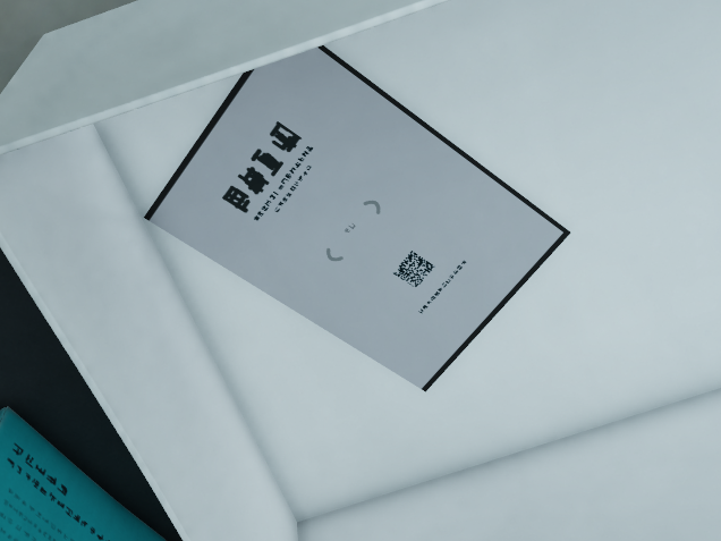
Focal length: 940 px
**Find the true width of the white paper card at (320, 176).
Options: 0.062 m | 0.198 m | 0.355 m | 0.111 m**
0.111 m

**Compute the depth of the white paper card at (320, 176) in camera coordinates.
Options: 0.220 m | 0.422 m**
0.422 m

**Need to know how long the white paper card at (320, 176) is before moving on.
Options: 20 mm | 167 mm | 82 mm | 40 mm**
167 mm

